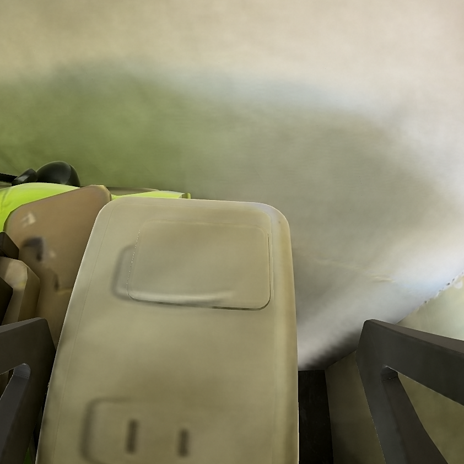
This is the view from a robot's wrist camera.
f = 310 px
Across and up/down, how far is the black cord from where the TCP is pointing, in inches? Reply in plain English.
Move 4.7 inches left and 1.3 inches up to align with the black cord.
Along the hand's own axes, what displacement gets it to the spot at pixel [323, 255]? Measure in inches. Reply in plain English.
In the end effector's own frame, reaching the spot at pixel [323, 255] takes a move of 5.7 inches right, 3.5 inches down and 11.2 inches forward.
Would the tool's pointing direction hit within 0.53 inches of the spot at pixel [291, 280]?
No.
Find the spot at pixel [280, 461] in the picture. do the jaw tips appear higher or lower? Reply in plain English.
In the picture, the jaw tips appear higher than the spot at pixel [280, 461].
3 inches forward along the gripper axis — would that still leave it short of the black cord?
Yes.
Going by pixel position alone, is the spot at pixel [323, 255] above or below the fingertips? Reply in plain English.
In the picture, the spot at pixel [323, 255] is above the fingertips.
